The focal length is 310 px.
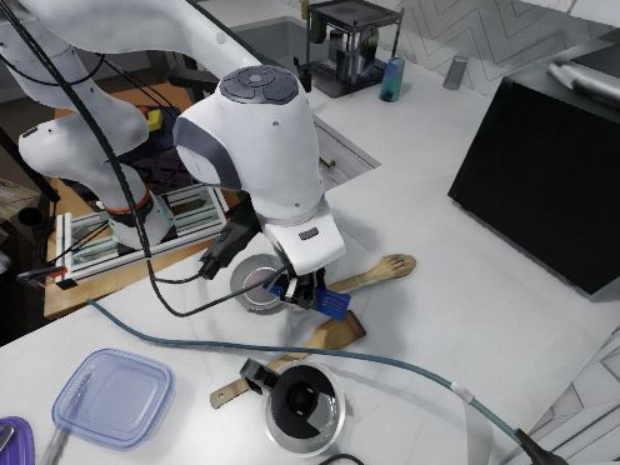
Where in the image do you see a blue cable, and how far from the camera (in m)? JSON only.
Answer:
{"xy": [481, 453], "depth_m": 0.359}

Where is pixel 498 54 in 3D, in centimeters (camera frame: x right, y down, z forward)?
(68.3, -64.7, 111.8)

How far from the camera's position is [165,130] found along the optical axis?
1.014 meters

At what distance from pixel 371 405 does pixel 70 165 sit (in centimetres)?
76.3

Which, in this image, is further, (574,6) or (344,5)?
(344,5)

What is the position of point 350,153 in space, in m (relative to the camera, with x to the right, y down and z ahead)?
(0.142, -0.278, 1.072)

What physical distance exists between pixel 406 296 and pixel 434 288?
6.7 centimetres

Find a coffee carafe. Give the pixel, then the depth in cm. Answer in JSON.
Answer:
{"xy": [313, 420], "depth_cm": 49.2}

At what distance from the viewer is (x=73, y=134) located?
629 millimetres

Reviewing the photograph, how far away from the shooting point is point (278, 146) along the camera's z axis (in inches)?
10.54

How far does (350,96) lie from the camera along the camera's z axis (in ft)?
3.936

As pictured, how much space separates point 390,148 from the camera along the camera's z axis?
38.69 inches

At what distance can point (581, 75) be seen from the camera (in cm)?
51.0

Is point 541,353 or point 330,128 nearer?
point 541,353

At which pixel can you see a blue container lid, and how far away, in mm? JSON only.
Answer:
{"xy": [91, 411], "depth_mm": 441}

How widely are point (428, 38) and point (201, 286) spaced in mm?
1364

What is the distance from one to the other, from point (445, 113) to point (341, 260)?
78.3 cm

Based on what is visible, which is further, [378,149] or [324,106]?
[324,106]

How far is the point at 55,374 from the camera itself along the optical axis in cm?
53.6

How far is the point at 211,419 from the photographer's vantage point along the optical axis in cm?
49.6
